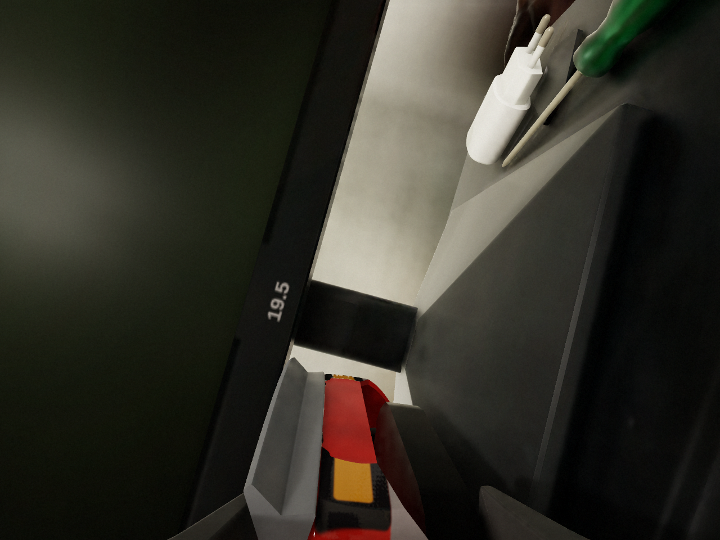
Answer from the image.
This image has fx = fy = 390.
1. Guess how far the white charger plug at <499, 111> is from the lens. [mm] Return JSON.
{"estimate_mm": 212}
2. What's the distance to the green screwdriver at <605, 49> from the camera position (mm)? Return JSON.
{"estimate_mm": 136}
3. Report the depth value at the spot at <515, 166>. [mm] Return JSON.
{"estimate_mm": 215}
